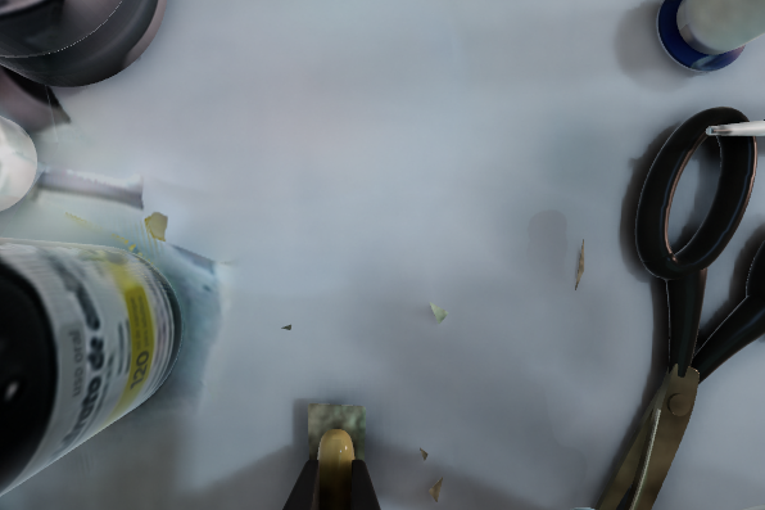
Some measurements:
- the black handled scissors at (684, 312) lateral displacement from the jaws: 0.106 m right
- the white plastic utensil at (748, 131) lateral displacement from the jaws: 0.118 m right
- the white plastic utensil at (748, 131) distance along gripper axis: 0.041 m
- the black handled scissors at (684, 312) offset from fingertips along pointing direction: 0.027 m
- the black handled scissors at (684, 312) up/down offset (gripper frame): 0.035 m up
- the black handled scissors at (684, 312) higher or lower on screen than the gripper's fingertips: higher
